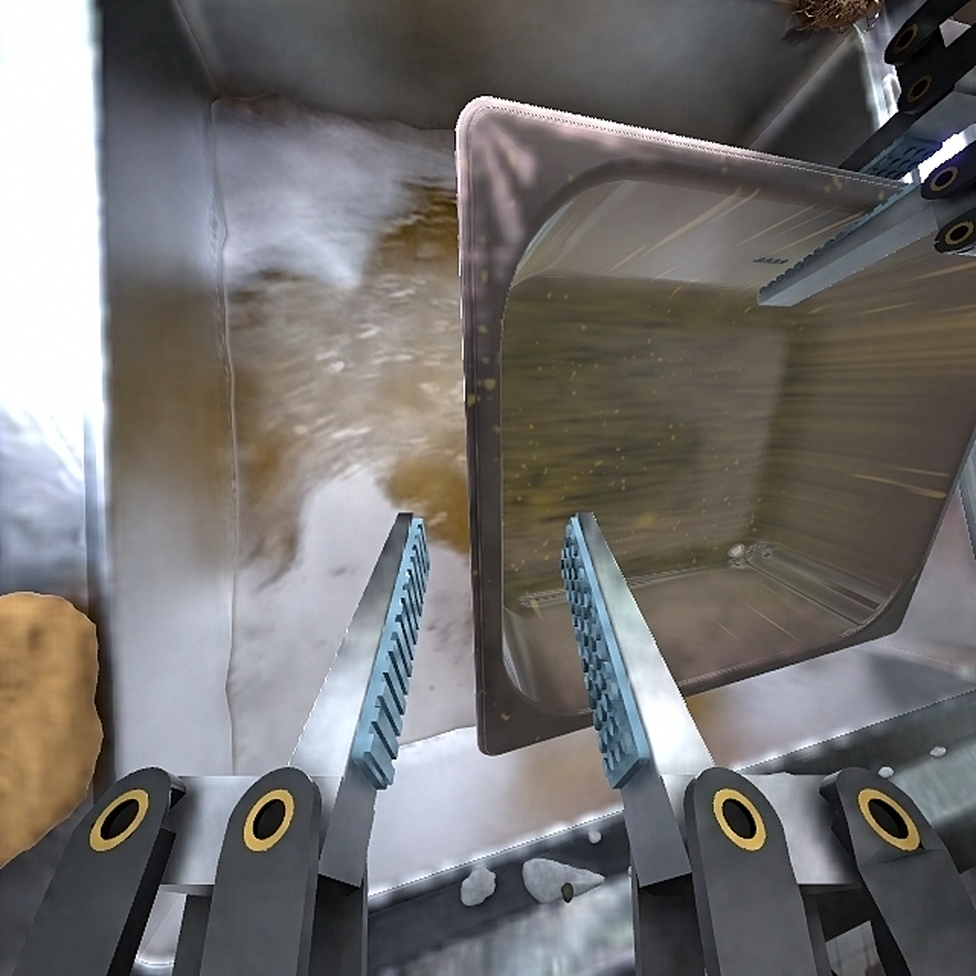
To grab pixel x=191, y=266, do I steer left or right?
Left.
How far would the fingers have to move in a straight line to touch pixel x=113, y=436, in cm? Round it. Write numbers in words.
Seventeen centimetres.
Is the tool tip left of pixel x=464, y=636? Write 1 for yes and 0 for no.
0
